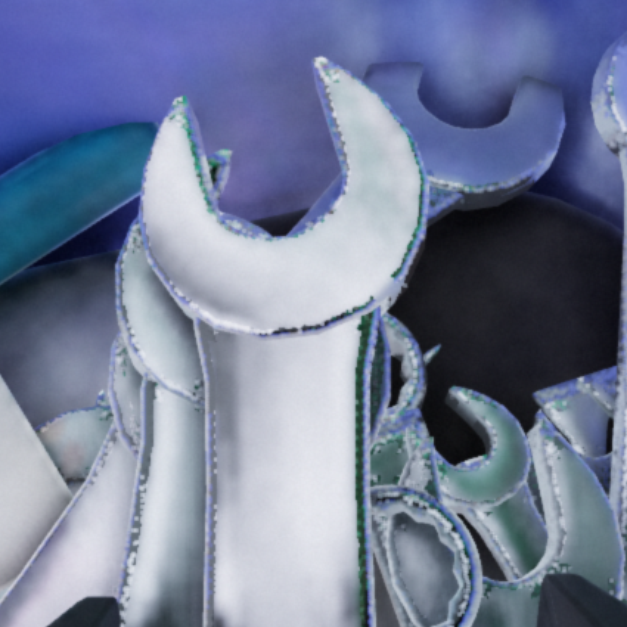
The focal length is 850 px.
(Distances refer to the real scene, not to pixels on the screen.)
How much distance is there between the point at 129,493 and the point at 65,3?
0.280 feet

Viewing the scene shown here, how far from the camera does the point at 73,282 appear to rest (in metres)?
0.167

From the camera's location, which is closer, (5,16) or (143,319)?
(143,319)

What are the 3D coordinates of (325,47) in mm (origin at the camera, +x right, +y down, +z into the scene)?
(2, -49, 156)

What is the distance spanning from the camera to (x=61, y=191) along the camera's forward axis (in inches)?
6.28

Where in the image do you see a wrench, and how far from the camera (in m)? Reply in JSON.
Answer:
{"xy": [300, 353], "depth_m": 0.091}

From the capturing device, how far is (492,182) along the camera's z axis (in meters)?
0.149

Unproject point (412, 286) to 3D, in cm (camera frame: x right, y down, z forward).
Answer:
(1.8, -0.5, 15.9)

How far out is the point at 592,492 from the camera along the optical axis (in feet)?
0.327

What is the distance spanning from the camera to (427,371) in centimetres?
15.1

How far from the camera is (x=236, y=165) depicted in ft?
0.575

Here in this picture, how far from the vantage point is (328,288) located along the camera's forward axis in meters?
0.092

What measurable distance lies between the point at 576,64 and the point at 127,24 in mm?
81

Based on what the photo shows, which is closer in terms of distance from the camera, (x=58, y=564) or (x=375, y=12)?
(x=58, y=564)

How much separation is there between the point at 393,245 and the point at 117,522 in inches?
1.81

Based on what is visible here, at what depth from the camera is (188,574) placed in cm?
9.3

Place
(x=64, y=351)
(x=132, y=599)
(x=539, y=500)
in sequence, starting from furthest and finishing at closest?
(x=64, y=351), (x=539, y=500), (x=132, y=599)
